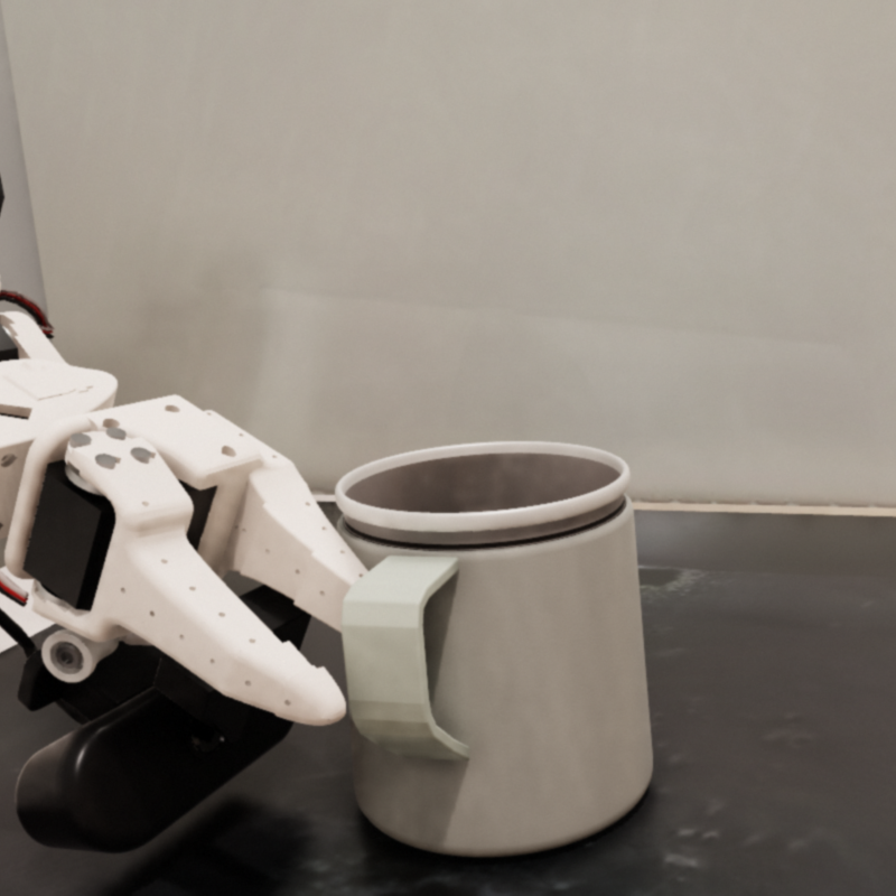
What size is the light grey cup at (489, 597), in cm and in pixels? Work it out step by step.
Physical size ≈ 13.1 cm
Edges: (477, 442), (509, 855)
Apparent size = sqrt((509 - 477)^2 + (855 - 442)^2) = 414 px
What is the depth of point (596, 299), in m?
0.631
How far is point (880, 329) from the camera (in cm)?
59.5
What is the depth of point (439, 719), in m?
0.294
